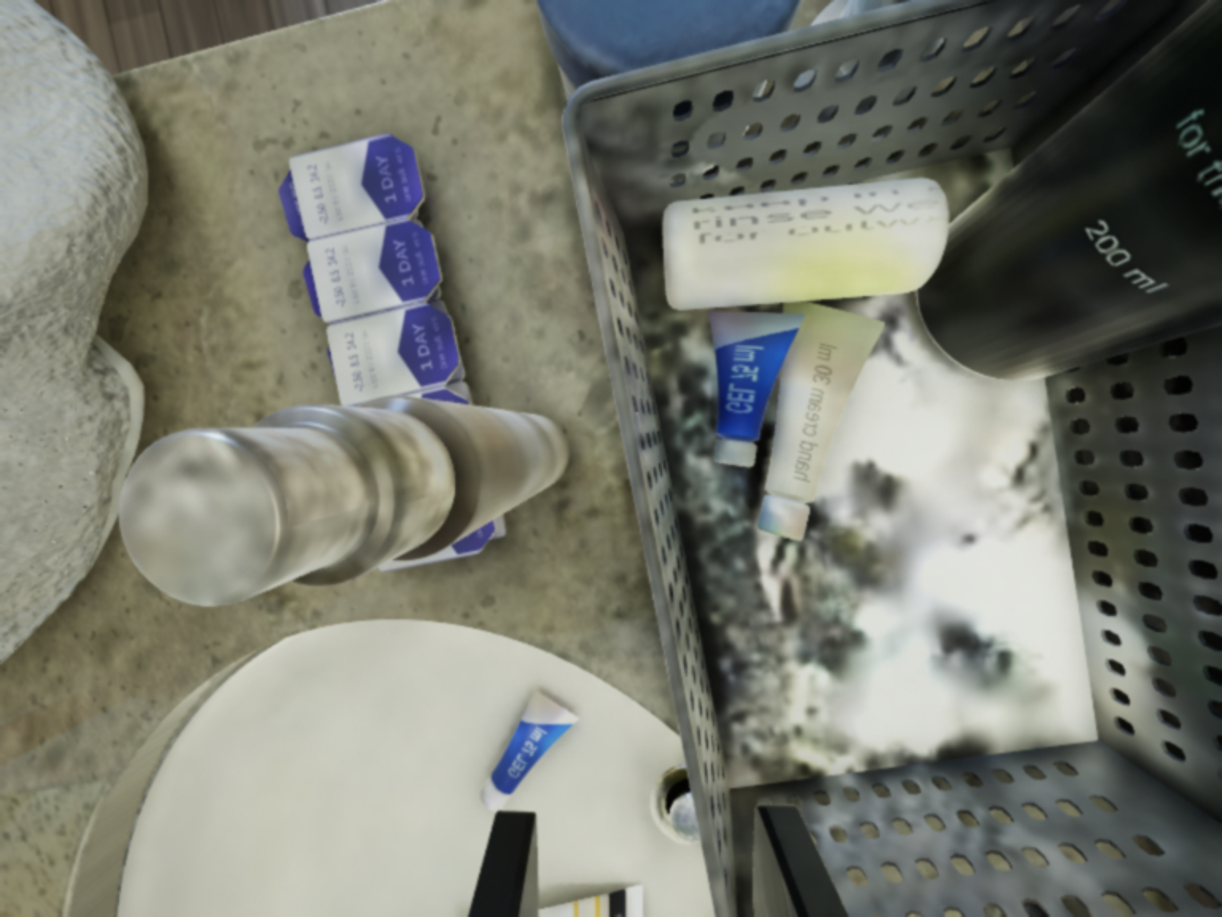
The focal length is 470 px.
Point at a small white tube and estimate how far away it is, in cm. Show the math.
Pixel: (812, 394)
Edges: (778, 534), (835, 309)
Size in the image = sqrt((835 - 778)^2 + (534 - 309)^2) = 232 px
Physical size: about 7.8 cm
Depth = focal length * physical size / size in the image = 470 * 7.8 / 232 = 15.8 cm
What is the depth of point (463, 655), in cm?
30.9
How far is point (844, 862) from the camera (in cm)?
14.3
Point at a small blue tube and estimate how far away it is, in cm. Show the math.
Pixel: (764, 335)
Edges: (751, 466), (756, 312)
Size in the image = sqrt((756 - 751)^2 + (466 - 312)^2) = 154 px
Physical size: about 5.2 cm
Depth = focal length * physical size / size in the image = 470 * 5.2 / 154 = 15.9 cm
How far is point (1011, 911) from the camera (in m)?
0.123
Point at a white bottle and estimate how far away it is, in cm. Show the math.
Pixel: (742, 257)
Edges: (663, 259), (948, 232)
Size in the image = sqrt((948 - 663)^2 + (259 - 232)^2) = 286 px
Physical size: about 7.7 cm
Depth = focal length * physical size / size in the image = 470 * 7.7 / 286 = 12.7 cm
